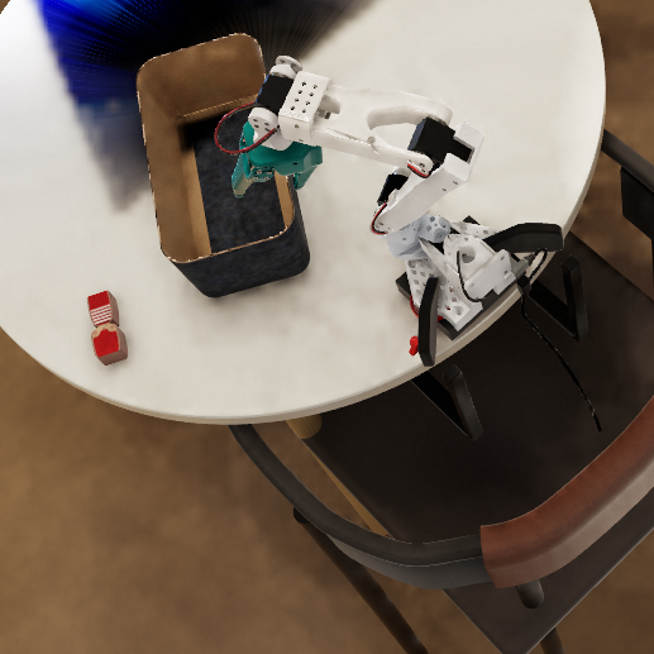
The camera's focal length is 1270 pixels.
Prompt: Who's farther from the camera here, the red striped block at (105, 309) or point (357, 146)?
Options: the red striped block at (105, 309) | point (357, 146)
Response: the red striped block at (105, 309)

Prompt: Distance from the red striped block at (105, 309) to point (181, 449)?
Options: 0.37 meters | 0.17 meters | 0.79 meters | 0.08 meters
Response: 0.79 meters

Prompt: distance camera point (13, 359)
Options: 1.23 meters | 2.21 meters | 7.12 meters | 3.96 meters
Response: 2.21 meters

Prompt: Please tell me the depth of point (496, 434) as seen from the camera.
Options: 1.46 meters | 0.87 meters
Response: 1.46 meters

Prompt: Between point (181, 449) and point (6, 92), which is at greater depth?
Options: point (6, 92) | point (181, 449)
Response: point (181, 449)

Prompt: camera to point (548, 521) distance pls
Options: 0.54 meters | 2.42 meters | 1.15 meters
Response: 1.15 meters

Prompt: does point (509, 463) exceed 0.76 meters in distance from the camera
Options: No | Yes
Response: Yes

